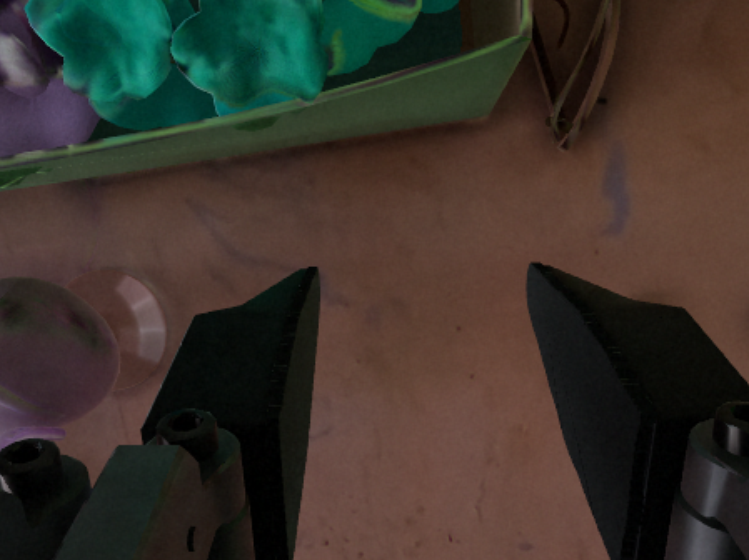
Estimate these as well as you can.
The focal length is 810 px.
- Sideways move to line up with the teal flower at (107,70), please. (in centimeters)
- It's 6.9 centimeters to the left.
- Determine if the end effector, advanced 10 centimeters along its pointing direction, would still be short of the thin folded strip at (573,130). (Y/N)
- Y.
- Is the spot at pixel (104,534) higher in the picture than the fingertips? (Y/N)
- N.
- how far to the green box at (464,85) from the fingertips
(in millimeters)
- Around 97 millimeters, I'd say.
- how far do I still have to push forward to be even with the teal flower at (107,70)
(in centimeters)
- About 6.3 centimeters, forward only.
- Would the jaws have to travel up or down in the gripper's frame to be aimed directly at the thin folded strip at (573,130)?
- It's down.
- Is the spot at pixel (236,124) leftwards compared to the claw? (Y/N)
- Y.
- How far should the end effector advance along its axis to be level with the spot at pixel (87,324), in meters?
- 0.102 meters forward.
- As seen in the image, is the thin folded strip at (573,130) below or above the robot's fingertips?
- In the image, the thin folded strip at (573,130) is above the robot's fingertips.
